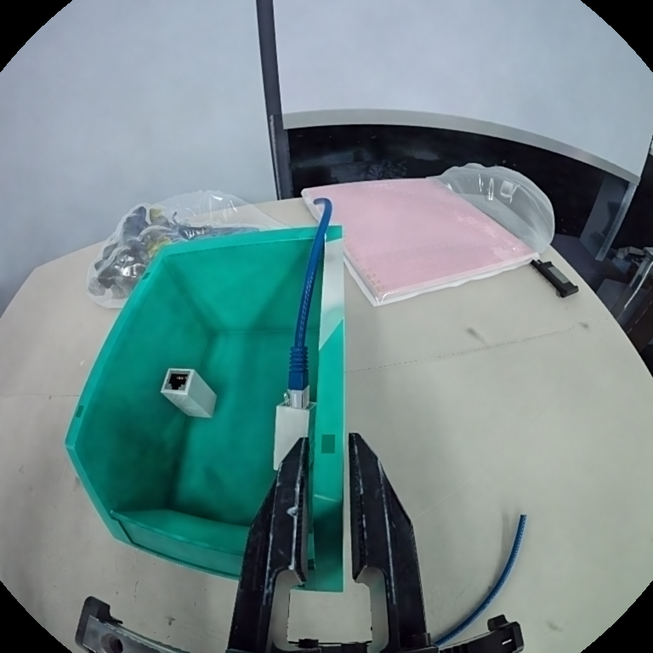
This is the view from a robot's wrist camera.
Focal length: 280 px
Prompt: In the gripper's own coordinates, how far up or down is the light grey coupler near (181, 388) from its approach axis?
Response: Down: 1.6cm

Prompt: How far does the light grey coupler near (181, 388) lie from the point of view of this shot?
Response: 14.3cm

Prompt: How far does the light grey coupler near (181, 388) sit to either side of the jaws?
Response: Left: 8.2cm

